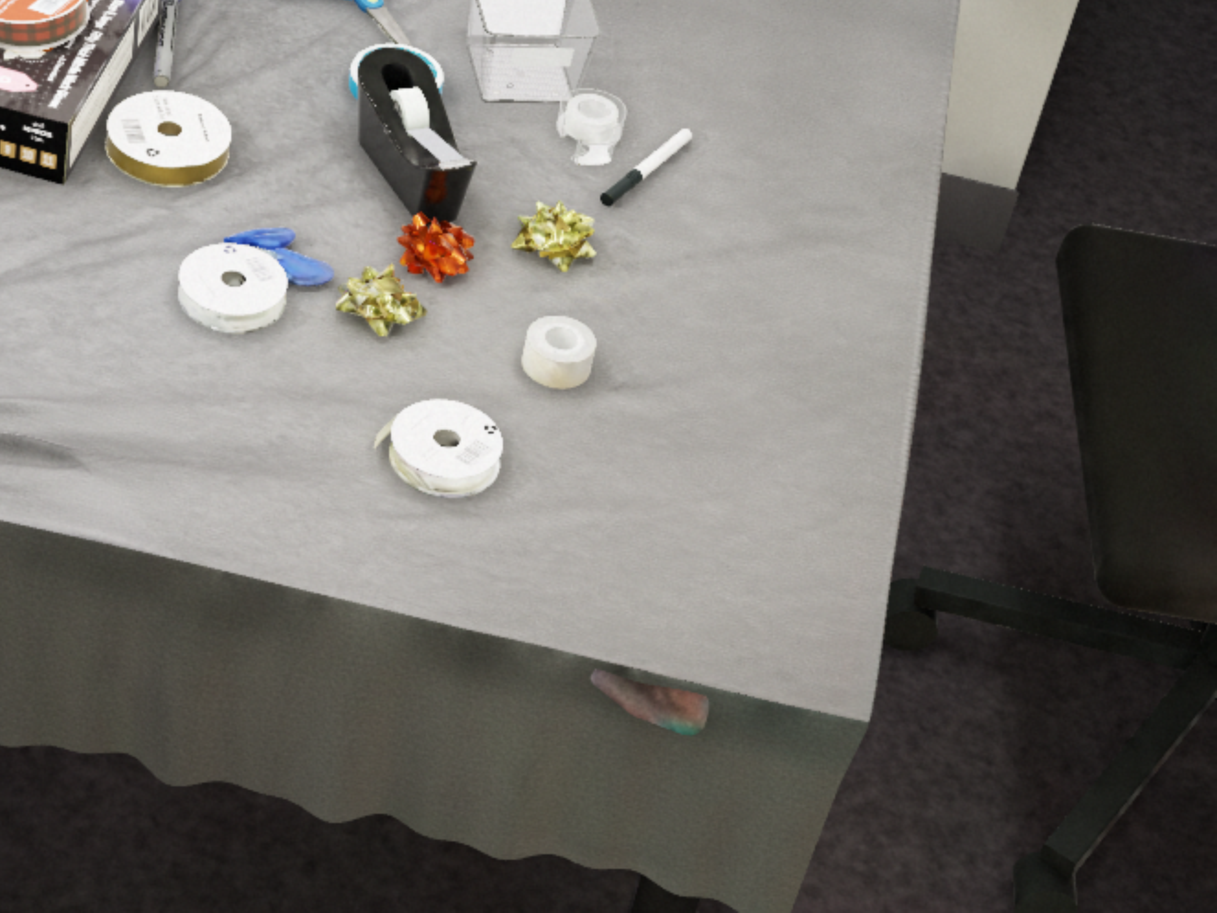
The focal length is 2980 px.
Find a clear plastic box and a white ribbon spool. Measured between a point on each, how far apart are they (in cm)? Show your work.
Clear plastic box: pixel (522, 17), depth ≈ 255.6 cm
White ribbon spool: pixel (463, 439), depth ≈ 216.8 cm
Difference in the image plane ≈ 35.8 cm
Depth difference = 255.6 - 216.8 = 38.8 cm
Distance = √(difference in the image plane² + depth difference²) = √(35.8² + 38.8²) = 52.8 cm
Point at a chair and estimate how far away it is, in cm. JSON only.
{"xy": [1129, 335], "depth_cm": 282.6}
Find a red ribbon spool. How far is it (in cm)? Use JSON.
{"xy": [33, 0], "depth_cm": 236.8}
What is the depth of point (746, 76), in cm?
259.6
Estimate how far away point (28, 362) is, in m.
2.19
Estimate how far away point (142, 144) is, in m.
2.37
